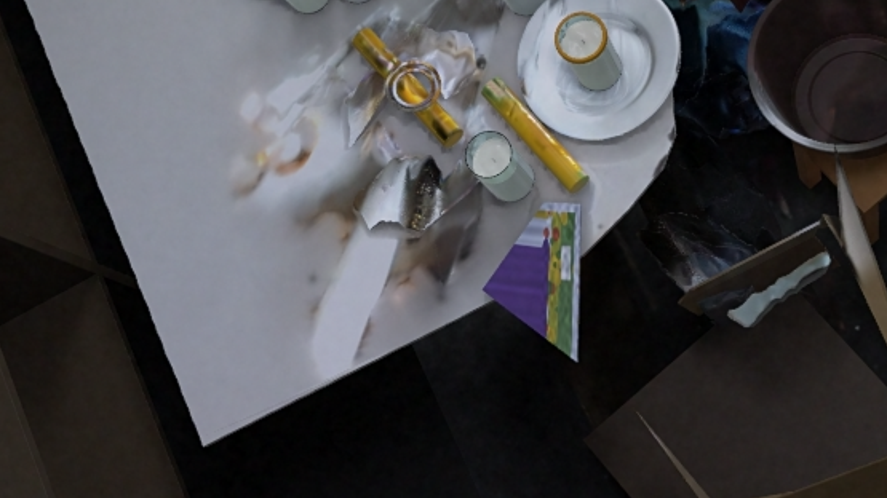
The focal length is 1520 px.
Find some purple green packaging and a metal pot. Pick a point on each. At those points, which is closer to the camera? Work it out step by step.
Purple green packaging: pixel (532, 281), depth ≈ 220.3 cm
Metal pot: pixel (825, 82), depth ≈ 260.5 cm
Compare the depths: 220.3 < 260.5
Closer to the camera: purple green packaging
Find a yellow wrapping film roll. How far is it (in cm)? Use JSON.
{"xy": [365, 42], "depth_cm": 233.6}
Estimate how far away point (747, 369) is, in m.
2.784
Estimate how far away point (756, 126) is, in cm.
291.1
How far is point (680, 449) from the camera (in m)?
2.783
